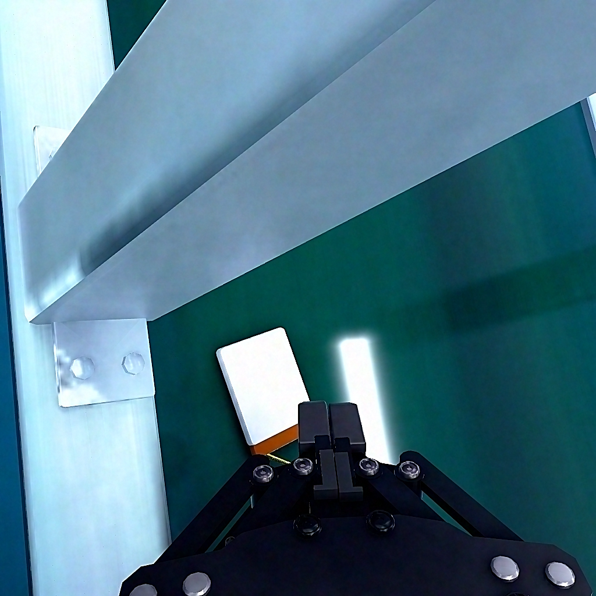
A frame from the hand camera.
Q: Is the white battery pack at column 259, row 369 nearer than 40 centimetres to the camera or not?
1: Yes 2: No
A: 1
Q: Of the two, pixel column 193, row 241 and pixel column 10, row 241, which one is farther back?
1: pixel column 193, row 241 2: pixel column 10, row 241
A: 2
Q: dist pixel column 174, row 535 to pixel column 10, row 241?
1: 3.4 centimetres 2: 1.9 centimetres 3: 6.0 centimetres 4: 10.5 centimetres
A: 4
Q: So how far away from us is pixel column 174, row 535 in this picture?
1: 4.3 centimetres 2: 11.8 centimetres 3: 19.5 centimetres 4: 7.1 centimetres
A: 3
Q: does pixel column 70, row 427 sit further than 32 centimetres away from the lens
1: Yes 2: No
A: 2
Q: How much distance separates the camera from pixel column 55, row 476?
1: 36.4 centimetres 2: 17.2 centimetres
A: 2
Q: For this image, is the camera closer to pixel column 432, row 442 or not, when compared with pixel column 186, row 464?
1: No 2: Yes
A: 1
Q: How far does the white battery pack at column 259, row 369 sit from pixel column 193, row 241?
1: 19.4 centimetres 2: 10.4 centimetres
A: 2
